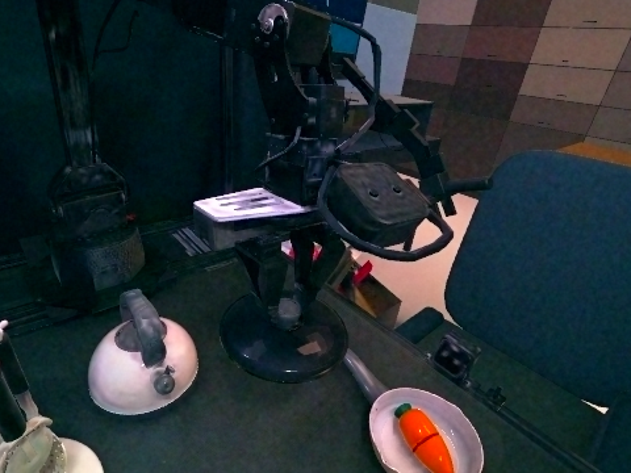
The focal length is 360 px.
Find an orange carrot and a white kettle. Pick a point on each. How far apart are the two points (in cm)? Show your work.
Orange carrot: pixel (418, 432), depth ≈ 37.5 cm
White kettle: pixel (162, 364), depth ≈ 39.7 cm
Difference in the image plane ≈ 28.6 cm
Depth difference = 39.7 − 37.5 = 2.2 cm
Distance = √(difference in the image plane² + depth difference²) = √(28.6² + 2.2²) = 28.7 cm
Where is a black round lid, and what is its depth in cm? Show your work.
Location: (318, 346)
Opposite edges: (219, 336), (348, 336)
Size in pixels = 348 − 219 = 129 px
Real size ≈ 11.6 cm
Depth = focal length × real size / size in pixels = 360 × 11.6 / 129 = 32.4 cm
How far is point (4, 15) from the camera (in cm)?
57.1
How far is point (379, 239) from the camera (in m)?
0.20
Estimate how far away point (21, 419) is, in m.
0.24
